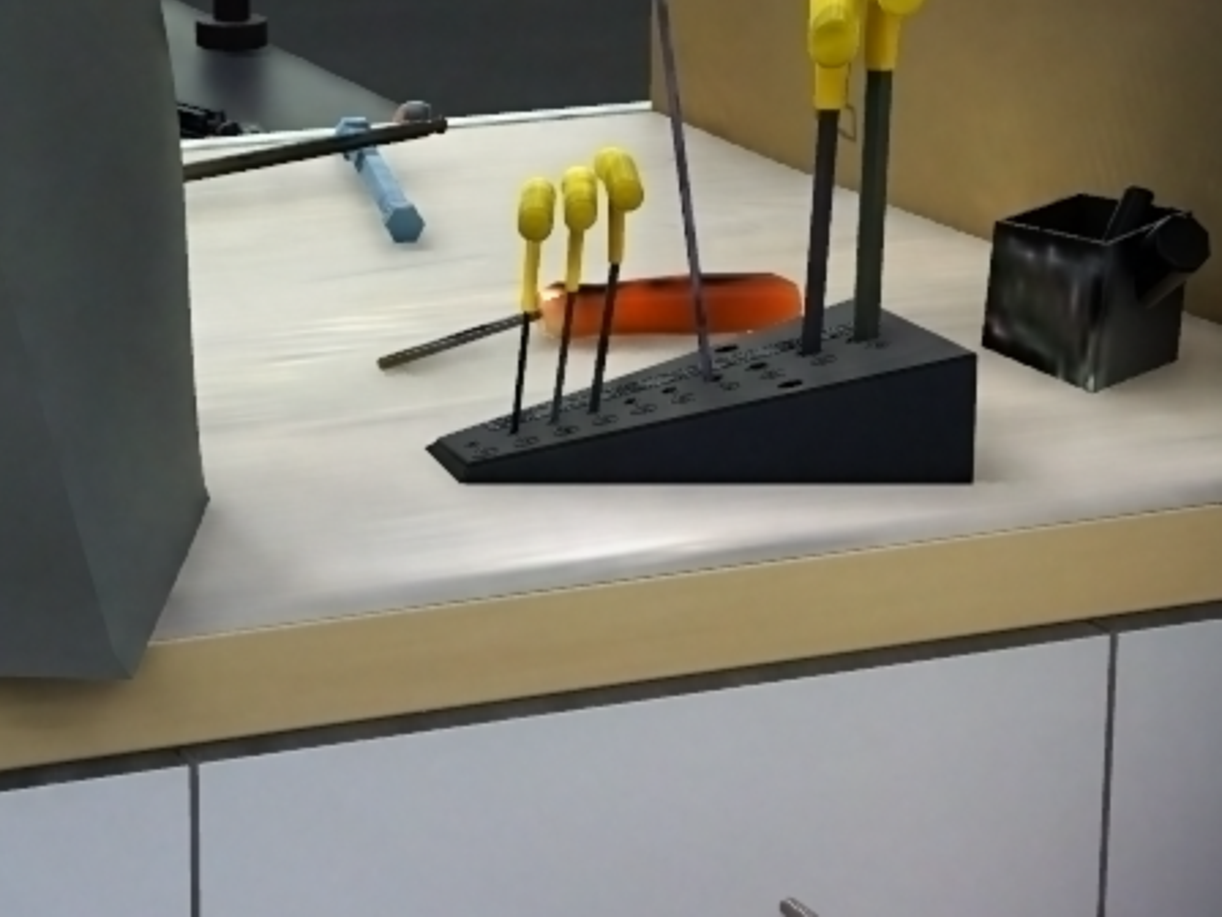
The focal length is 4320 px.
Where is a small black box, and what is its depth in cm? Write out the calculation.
Pixel: (1084, 320)
Edge pixels: (992, 251), (1181, 311)
Size in the image = √((1181 - 992)² + (311 - 251)²) = 198 px
Physical size ≈ 8.7 cm
Depth = focal length × physical size / size in the image = 4320 × 8.7 / 198 = 189.8 cm
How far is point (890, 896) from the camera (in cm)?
166.5
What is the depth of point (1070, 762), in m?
1.684
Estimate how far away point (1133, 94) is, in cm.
200.0
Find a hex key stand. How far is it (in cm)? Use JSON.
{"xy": [686, 421], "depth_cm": 169.9}
